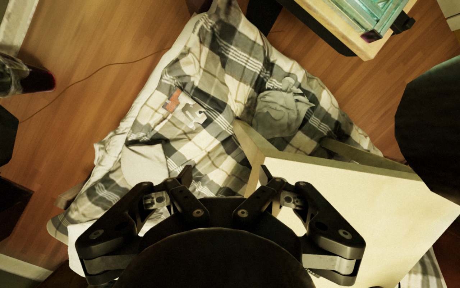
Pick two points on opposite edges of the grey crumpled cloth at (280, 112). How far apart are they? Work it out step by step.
Physical span: about 21.9 cm
Opposite edges: (263, 92), (296, 131)
Span in the image = sqrt((296 - 263)^2 + (131 - 92)^2) = 51 px
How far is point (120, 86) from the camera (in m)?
1.145
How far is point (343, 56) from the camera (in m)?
1.212
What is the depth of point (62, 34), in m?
1.017
